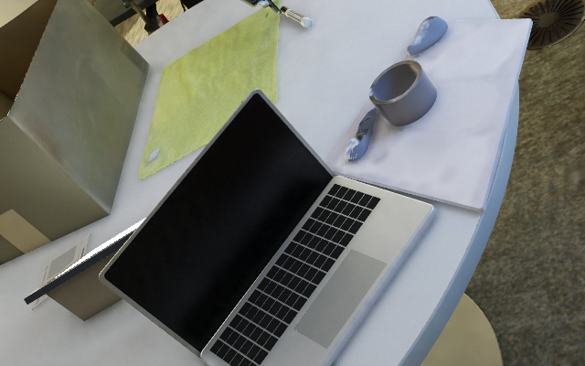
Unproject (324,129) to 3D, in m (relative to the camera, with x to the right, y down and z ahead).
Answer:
(0.051, -0.086, 1.376)

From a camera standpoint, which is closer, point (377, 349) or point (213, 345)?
point (377, 349)

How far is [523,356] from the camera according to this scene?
5.769ft

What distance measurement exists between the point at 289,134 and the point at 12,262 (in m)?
0.783

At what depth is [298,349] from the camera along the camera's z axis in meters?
1.073

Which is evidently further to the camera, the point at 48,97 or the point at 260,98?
the point at 48,97

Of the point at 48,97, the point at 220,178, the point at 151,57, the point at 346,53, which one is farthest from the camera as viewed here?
the point at 151,57

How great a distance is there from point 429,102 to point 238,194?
30.5 cm

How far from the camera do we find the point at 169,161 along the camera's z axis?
5.240 ft

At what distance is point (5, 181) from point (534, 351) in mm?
1091

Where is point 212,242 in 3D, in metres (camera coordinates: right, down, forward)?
(-0.109, 0.082, 1.171)

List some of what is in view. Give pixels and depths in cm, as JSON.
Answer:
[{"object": "dry erase marker", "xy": [291, 16], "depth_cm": 166.2}, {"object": "laptop", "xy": [221, 246], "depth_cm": 117.9}]

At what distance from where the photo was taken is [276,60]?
1.609 metres

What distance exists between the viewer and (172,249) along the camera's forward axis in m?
1.141

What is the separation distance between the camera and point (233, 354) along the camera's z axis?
1.135 meters

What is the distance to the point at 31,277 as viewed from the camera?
1.627m

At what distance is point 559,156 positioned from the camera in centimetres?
205.0

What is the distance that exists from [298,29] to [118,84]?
1.373 ft
